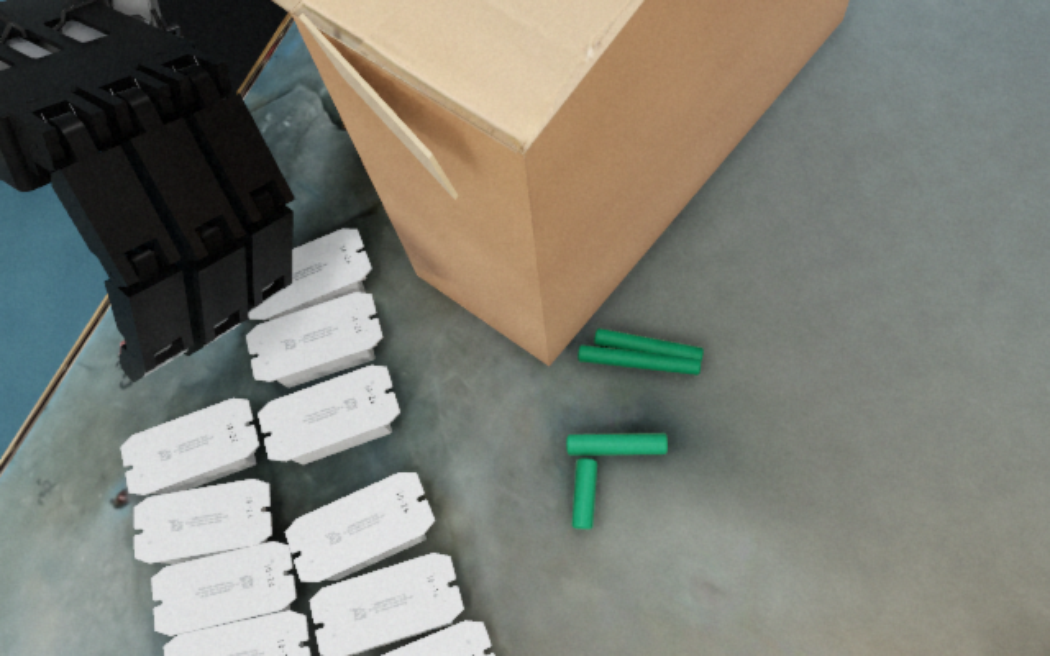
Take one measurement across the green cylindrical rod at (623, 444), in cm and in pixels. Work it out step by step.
Real size ≈ 5.9 cm
Edge pixels: (566, 444), (667, 444)
Apparent size = 667 - 566 = 101 px
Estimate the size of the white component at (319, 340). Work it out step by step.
Real size ≈ 8.4 cm
Edge pixels: (251, 363), (378, 321)
Apparent size = √((378 - 251)² + (363 - 321)²) = 134 px
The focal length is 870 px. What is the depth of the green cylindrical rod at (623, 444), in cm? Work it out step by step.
Distance = focal length × real size / apparent size = 870 × 5.9 / 101 = 50.8 cm
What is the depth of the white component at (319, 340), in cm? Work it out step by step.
Distance = focal length × real size / apparent size = 870 × 8.4 / 134 = 54.5 cm
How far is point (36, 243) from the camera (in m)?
1.491
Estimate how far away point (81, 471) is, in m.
0.559
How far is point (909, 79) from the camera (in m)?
0.577
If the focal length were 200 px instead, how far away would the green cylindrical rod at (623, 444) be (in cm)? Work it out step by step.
Distance = focal length × real size / apparent size = 200 × 5.9 / 101 = 11.7 cm
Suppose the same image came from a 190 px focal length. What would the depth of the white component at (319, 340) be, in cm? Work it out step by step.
Distance = focal length × real size / apparent size = 190 × 8.4 / 134 = 11.9 cm
